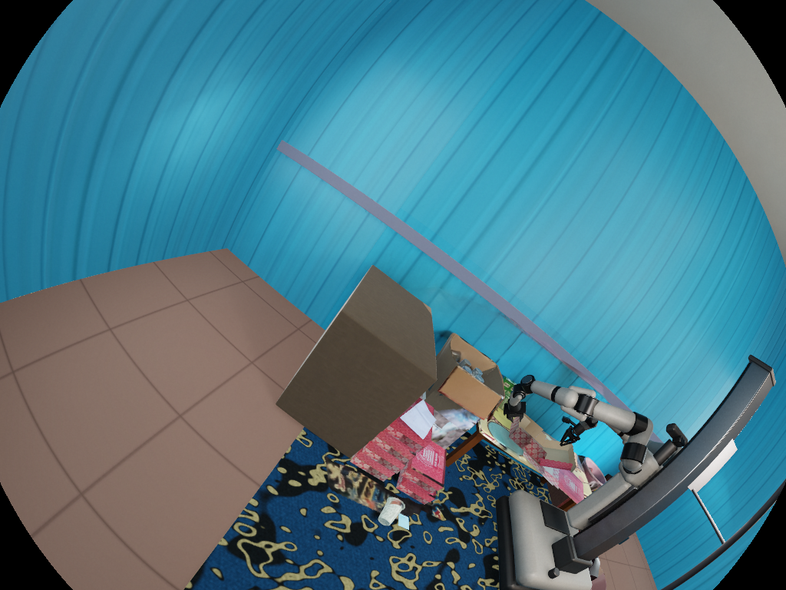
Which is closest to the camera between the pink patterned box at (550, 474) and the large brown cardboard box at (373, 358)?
the large brown cardboard box
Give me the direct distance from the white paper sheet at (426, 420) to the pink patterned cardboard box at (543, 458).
65 cm
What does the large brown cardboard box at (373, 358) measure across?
33 cm
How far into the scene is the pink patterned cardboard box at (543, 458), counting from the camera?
109 cm
